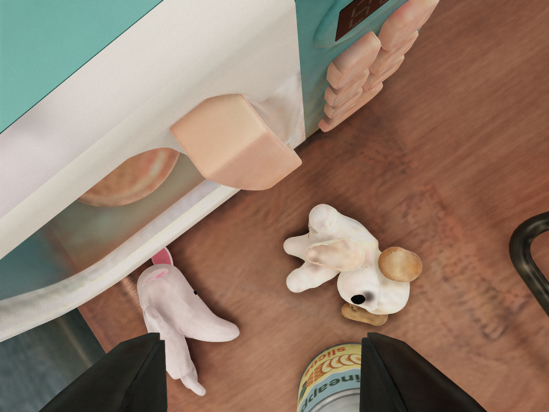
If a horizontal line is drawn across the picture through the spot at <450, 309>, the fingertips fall below it.
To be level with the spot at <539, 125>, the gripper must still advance 10.4 centimetres.
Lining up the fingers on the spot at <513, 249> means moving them 10.7 centimetres right and 1.9 centimetres up.
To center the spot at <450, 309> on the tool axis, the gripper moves 10.0 centimetres right and 2.5 centimetres down.
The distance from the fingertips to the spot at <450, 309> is 14.2 centimetres.
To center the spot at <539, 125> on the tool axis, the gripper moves 14.5 centimetres right and 7.6 centimetres up.
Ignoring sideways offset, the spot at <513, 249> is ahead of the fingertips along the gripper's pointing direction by 6.1 centimetres.
